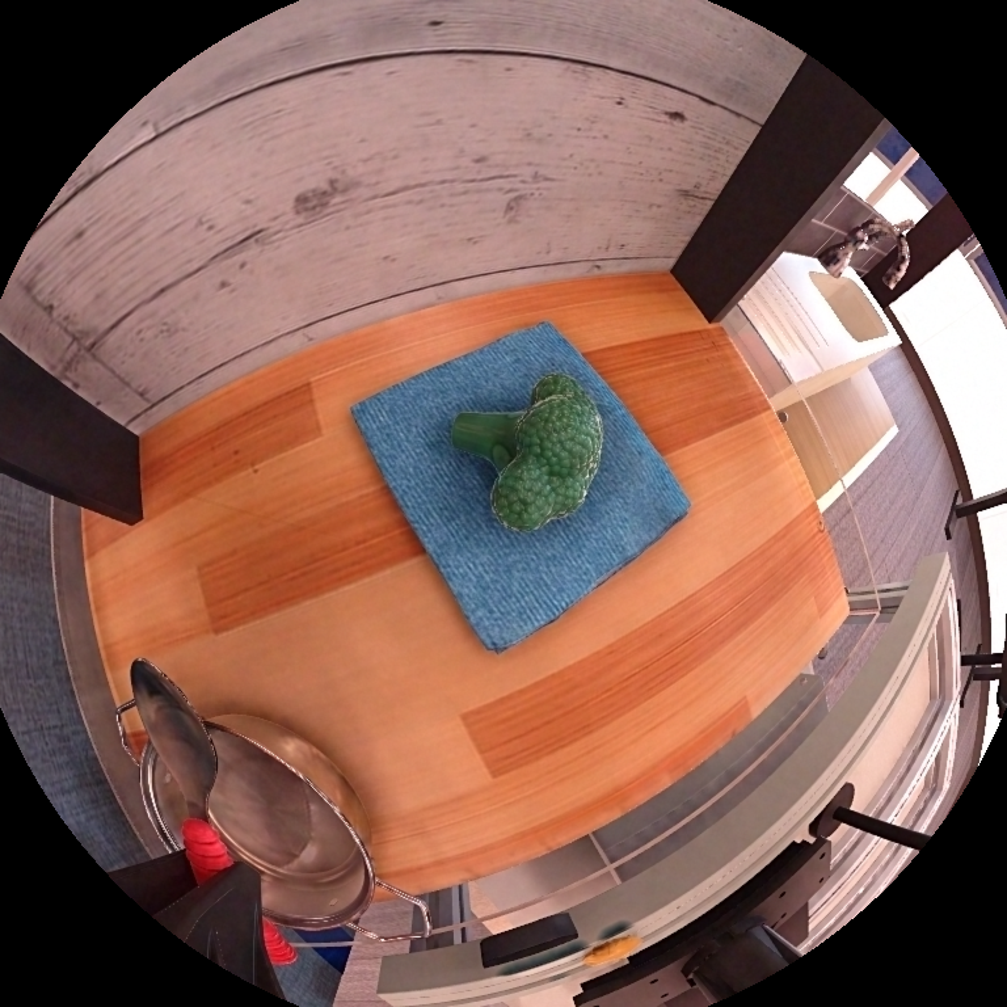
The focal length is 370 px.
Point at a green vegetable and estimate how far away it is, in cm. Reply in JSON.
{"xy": [564, 450], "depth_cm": 10.6}
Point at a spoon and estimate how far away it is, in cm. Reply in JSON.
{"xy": [163, 724], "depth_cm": 6.6}
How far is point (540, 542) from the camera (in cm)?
13.3
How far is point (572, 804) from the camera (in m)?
0.114
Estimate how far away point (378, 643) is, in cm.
12.2
